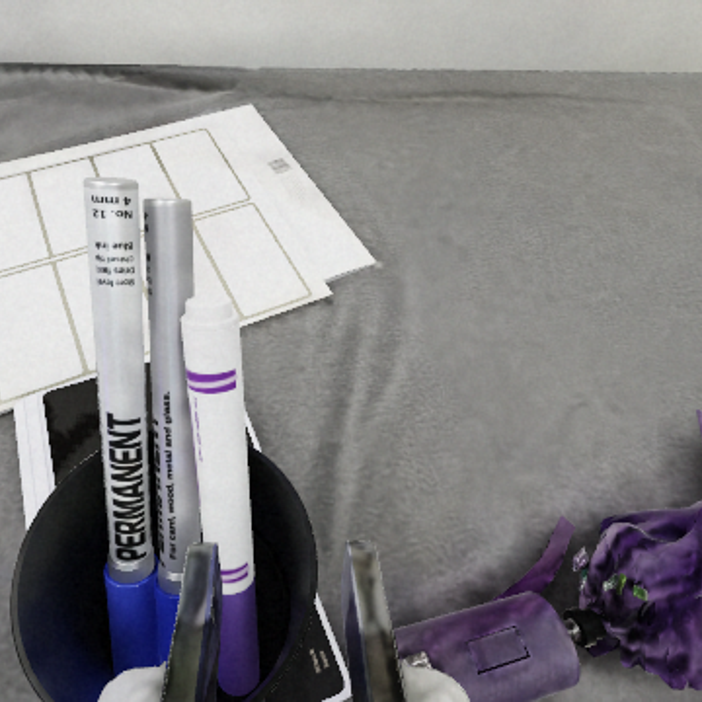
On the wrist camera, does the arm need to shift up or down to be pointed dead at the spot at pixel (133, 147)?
Up
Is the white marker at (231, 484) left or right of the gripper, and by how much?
Left by 0.015 m
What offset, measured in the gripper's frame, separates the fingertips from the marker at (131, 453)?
Left by 0.042 m, up by 0.012 m and forward by 0.028 m
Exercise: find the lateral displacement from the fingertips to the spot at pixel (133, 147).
Left by 0.123 m
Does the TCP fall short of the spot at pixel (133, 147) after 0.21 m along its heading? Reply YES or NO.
YES
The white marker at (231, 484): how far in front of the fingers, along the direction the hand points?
0.025 m
